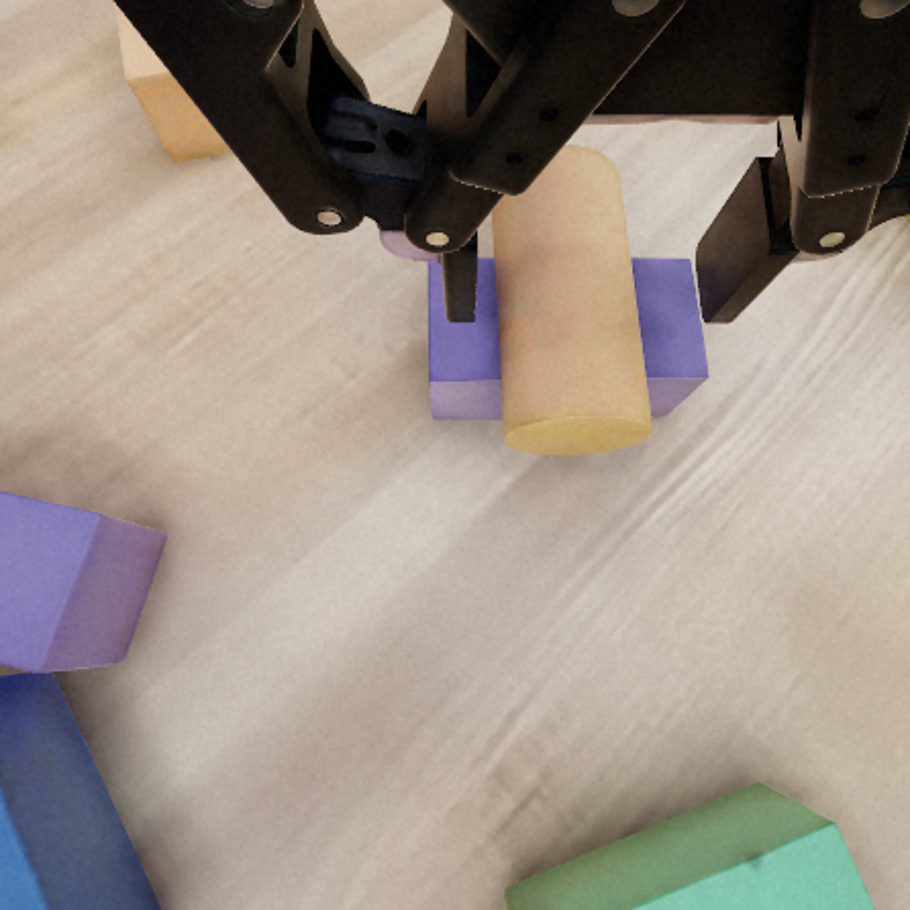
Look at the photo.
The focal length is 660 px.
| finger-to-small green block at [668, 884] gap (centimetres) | 13.5 |
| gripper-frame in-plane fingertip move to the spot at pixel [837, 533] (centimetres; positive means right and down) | [8.5, 5.4] |
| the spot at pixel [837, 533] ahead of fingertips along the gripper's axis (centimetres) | 5.3 |
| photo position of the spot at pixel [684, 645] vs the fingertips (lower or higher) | lower |
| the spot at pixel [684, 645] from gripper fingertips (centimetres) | 10.6 |
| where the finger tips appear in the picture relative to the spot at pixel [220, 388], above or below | above |
